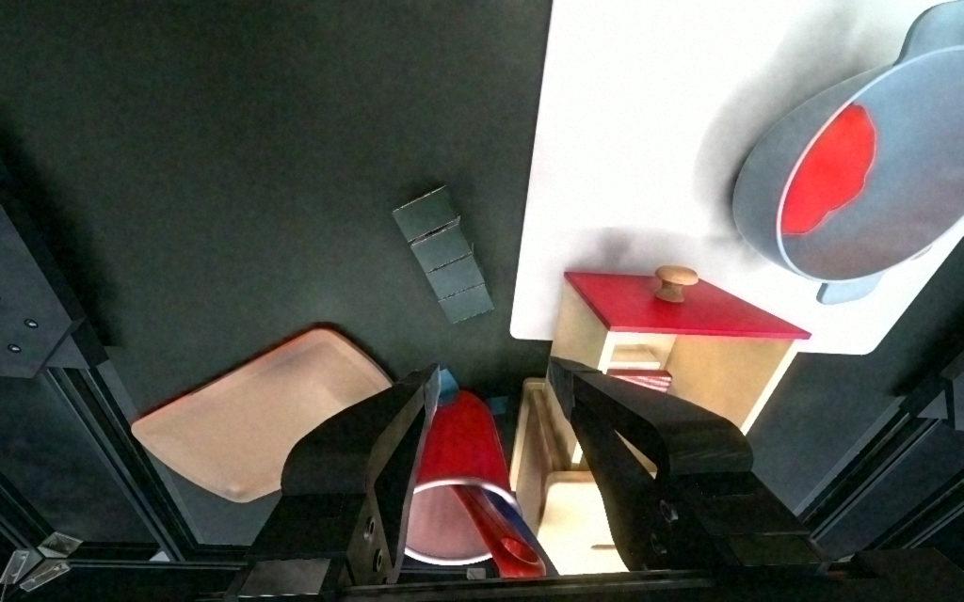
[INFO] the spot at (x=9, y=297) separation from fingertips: 34.8cm
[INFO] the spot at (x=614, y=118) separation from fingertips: 18.0cm
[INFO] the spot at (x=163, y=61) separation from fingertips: 27.2cm
